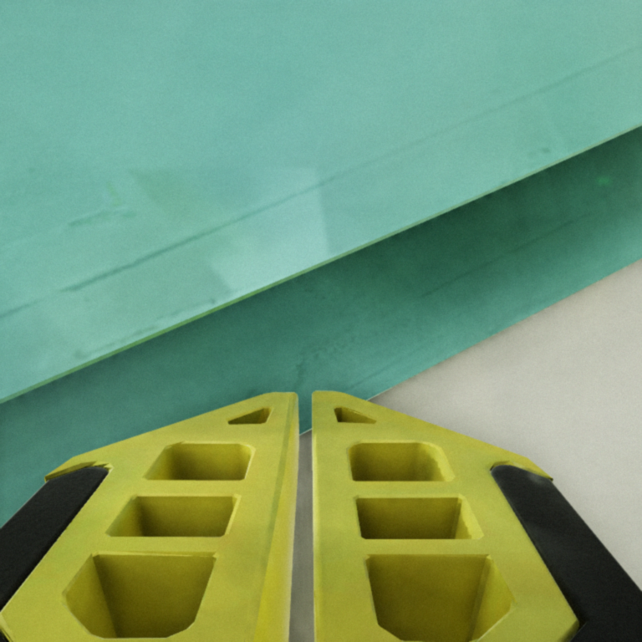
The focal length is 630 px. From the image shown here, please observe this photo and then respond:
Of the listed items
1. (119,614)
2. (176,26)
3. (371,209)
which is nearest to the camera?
(119,614)

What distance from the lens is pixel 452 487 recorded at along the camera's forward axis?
6.5 cm

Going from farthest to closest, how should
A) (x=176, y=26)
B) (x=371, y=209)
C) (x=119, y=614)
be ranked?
(x=176, y=26) → (x=371, y=209) → (x=119, y=614)

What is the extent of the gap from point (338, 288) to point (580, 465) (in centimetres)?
5.5

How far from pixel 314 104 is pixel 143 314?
0.144 ft

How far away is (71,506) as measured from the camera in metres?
0.062

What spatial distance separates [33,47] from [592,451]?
12.4 cm

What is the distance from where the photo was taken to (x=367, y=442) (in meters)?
0.077

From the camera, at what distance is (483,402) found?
0.386 ft

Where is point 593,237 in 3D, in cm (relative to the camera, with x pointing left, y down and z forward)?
(-5.5, -1.7, 12.7)

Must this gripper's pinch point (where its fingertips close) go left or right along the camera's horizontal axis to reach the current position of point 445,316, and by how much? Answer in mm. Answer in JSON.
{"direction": "right", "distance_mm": 27}

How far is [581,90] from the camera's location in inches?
3.83

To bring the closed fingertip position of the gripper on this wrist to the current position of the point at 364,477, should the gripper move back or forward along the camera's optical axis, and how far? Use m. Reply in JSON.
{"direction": "back", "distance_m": 0.023}

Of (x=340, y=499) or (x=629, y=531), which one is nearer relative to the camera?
(x=340, y=499)

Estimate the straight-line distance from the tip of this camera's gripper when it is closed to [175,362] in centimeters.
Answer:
3.2

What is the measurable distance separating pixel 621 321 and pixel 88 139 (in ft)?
0.334

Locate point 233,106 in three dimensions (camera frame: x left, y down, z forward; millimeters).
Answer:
(14, -35, 102)

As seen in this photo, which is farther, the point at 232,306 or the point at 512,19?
the point at 232,306

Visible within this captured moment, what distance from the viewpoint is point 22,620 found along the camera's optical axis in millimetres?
46

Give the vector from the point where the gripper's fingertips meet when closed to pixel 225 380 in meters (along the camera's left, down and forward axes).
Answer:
(0.016, -0.004, 0.017)

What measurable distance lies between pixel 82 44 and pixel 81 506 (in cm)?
8.6

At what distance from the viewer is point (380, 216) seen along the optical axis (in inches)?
3.52

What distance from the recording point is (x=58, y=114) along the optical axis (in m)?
0.105

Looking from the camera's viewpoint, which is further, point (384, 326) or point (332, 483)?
point (384, 326)

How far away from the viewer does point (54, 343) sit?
0.083m

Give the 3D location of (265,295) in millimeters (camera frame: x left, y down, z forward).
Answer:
(11, -5, 126)
